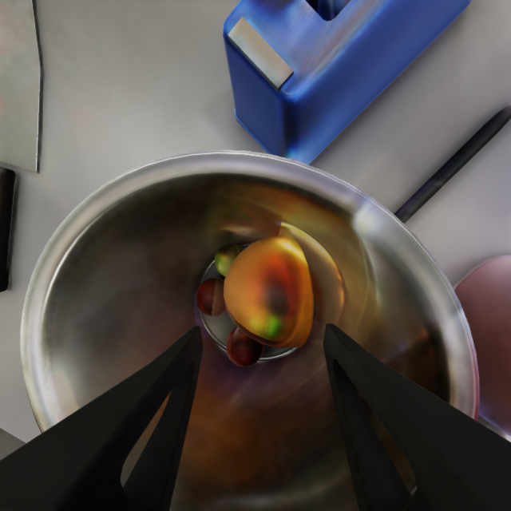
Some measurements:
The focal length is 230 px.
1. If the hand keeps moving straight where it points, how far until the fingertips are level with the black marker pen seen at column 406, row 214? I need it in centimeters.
7.6
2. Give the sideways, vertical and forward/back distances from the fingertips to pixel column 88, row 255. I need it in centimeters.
left: 7.6, up: 3.8, forward: 0.6
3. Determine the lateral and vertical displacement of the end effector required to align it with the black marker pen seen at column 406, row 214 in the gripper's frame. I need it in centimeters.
right: 9.8, up: 3.8
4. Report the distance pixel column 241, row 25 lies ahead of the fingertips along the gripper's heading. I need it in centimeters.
3.4
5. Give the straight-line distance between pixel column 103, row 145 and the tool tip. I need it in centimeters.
20.2
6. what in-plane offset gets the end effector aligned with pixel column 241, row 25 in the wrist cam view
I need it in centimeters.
left: 0.9, up: 12.2
